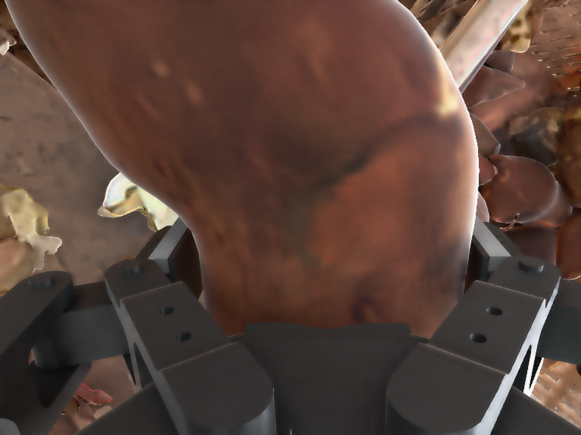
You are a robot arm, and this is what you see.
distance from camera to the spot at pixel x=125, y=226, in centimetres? 23.3
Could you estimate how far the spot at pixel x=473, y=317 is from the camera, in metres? 0.077
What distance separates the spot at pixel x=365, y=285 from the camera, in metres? 0.104
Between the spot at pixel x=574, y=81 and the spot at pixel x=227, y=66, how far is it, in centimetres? 56.3
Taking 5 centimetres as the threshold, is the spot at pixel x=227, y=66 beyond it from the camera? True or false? true
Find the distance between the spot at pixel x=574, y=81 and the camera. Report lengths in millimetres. 527
